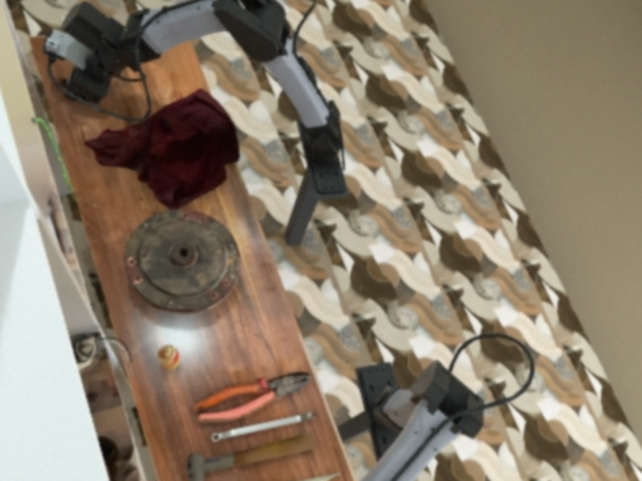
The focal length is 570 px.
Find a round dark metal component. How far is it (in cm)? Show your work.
Pixel: (210, 270)
Edge pixels: (124, 262), (239, 262)
Apparent span = 239 - 124 = 115 px
True span ≈ 21.1 cm
Depth = focal length · true span / apparent span = 570 · 21.1 / 115 = 104.6 cm
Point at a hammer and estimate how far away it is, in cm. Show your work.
Pixel: (265, 450)
Edge pixels: (188, 471), (311, 448)
Apparent span = √((311 - 188)² + (471 - 448)²) = 125 px
True span ≈ 22.9 cm
Depth = focal length · true span / apparent span = 570 · 22.9 / 125 = 104.4 cm
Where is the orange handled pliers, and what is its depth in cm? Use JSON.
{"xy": [289, 380], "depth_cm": 115.5}
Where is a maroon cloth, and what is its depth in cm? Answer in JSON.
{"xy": [177, 161], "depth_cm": 124.0}
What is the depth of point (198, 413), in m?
1.097
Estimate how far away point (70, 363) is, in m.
0.474
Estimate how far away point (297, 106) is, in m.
1.181
